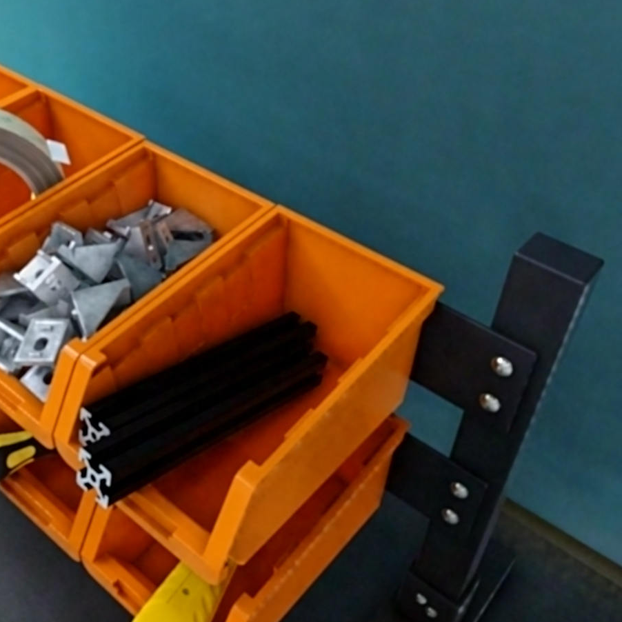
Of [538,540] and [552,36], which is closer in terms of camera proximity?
[552,36]

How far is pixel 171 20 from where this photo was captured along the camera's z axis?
0.64 meters

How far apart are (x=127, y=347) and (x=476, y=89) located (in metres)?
0.30

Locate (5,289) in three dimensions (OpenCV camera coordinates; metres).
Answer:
(-0.159, -0.011, 0.376)

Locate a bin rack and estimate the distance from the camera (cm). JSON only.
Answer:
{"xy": [476, 476], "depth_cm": 40.8}

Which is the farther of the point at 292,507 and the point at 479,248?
the point at 479,248

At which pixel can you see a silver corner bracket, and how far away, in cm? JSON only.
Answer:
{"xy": [5, 334], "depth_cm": 37.9}

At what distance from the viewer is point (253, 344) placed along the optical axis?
40.2cm

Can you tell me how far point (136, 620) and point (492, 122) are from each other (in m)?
0.38

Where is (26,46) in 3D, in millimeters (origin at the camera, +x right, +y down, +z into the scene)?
(-318, -296, 801)

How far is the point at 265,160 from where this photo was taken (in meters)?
0.65

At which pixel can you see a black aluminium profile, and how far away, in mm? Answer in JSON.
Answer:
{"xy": [136, 399], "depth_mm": 341}

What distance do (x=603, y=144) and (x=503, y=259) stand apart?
11.6 centimetres

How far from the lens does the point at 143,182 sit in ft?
1.46

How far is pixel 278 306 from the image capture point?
0.43 metres

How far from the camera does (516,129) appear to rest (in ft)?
1.59

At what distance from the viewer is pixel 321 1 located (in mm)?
532

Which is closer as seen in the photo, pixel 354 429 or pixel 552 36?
pixel 354 429

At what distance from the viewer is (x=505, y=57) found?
0.47 metres

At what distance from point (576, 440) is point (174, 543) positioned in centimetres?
37.8
